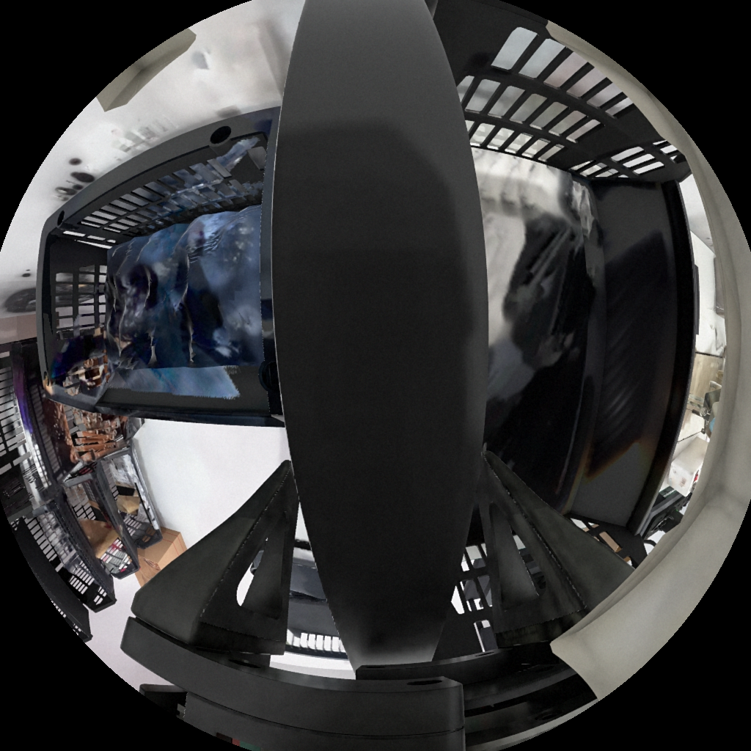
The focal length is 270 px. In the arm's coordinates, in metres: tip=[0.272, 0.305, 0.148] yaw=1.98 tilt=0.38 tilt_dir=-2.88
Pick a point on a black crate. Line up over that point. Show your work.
Black crate: pixel (539, 353)
Spot straight below the gripper: (375, 382)
Gap right in the image ≈ 0.146 m
Gap up in the image ≈ 0.026 m
Image right, in the arm's axes = (cos(yaw), sin(yaw)) = (cos(1.98), sin(1.98)) = (-0.398, 0.917)
Image up, in the arm's axes = (-sin(yaw), cos(yaw)) = (-0.917, -0.398)
Move = gap right * image right + gap up * image up = 0.146 * (-0.398, 0.917) + 0.026 * (-0.917, -0.398) = (-0.082, 0.124) m
Target = tip + move = (0.272, 0.305) + (-0.082, 0.124) = (0.190, 0.429) m
Distance to move = sqrt((-0.082)^2 + 0.124^2) = 0.149 m
Lined up to begin with (within 0.02 m)? 0.149 >= 0.02, so no
